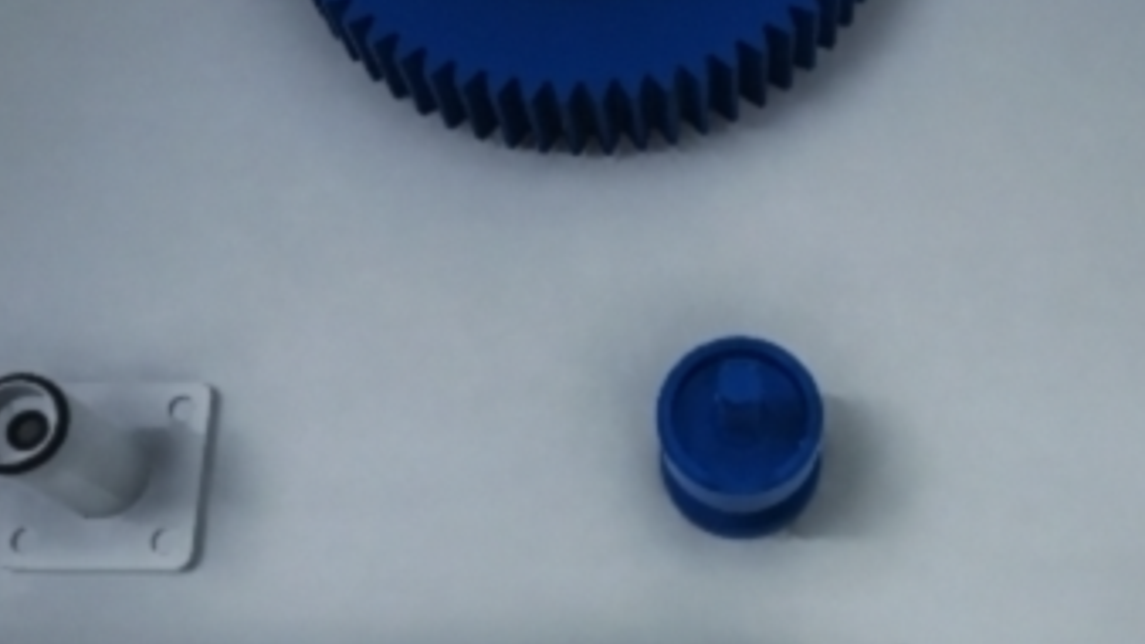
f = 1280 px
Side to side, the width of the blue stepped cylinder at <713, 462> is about thirteen millimetres.
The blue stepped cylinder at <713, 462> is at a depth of one hundred four millimetres.
